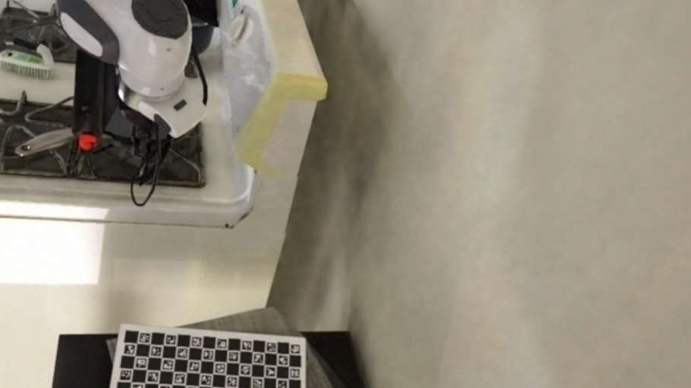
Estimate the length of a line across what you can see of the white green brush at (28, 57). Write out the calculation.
Real span ~ 10.6 cm
Opposite edges: (3, 51), (54, 64)
Span in pixels = sqrt((54 - 3)**2 + (64 - 51)**2) = 53 px
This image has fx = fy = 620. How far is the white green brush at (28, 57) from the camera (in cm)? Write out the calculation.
Distance from the camera = focal length * real span / span in pixels = 620 * 10.6 / 53 = 124.0 cm
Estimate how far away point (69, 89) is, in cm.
126.4
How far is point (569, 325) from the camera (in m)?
0.600
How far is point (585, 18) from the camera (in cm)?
60.6
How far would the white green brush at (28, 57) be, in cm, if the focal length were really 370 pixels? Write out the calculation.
Distance from the camera = focal length * real span / span in pixels = 370 * 10.6 / 53 = 74.0 cm
